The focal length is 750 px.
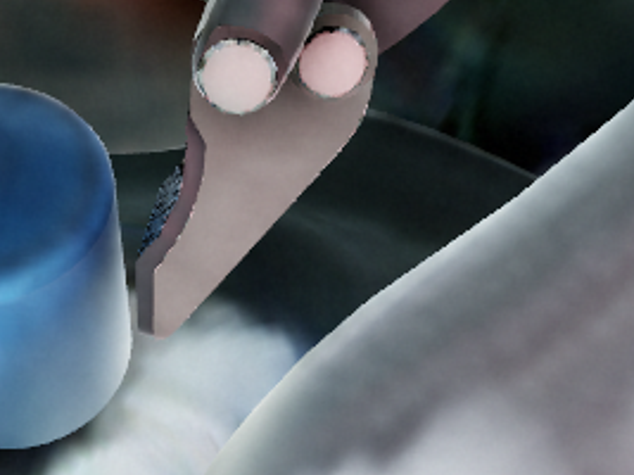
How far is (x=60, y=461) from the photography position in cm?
14.7

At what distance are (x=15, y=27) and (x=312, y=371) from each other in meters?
0.082

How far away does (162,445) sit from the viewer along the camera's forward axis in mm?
167

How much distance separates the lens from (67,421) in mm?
132

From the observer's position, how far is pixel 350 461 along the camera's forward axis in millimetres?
111

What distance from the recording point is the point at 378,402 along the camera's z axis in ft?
0.362

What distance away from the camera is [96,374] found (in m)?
0.128

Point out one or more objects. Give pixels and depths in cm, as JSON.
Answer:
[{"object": "blue cap", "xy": [34, 324], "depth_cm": 10.3}]

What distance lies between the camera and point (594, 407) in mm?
84

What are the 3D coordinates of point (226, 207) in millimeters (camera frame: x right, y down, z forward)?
(-12, -4, 94)

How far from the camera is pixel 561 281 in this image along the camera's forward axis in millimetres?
91

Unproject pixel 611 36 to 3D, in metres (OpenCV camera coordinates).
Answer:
(0.095, -0.067, 0.279)
